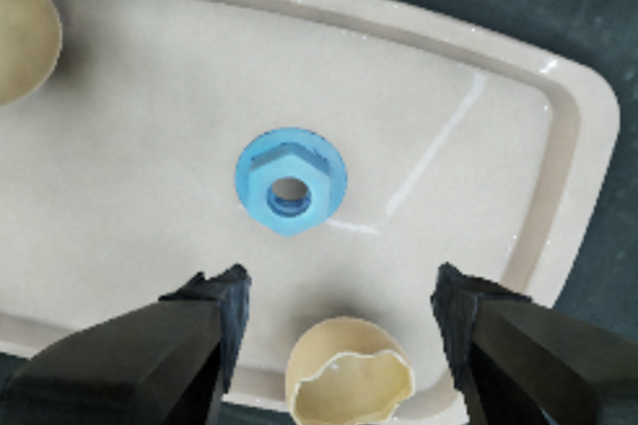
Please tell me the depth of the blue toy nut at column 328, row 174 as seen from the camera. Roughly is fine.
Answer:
17 cm
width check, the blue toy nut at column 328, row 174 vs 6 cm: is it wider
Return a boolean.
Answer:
false
